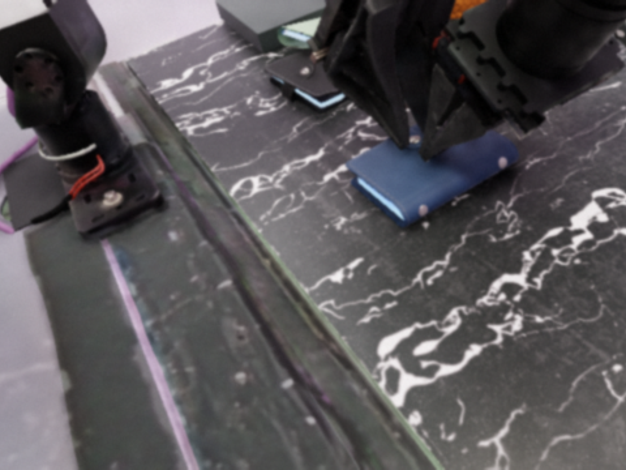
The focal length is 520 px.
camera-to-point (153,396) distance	30.8 centimeters
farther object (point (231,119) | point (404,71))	Point (231,119)
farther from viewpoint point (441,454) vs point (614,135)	Point (614,135)
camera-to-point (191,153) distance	51.4 centimeters
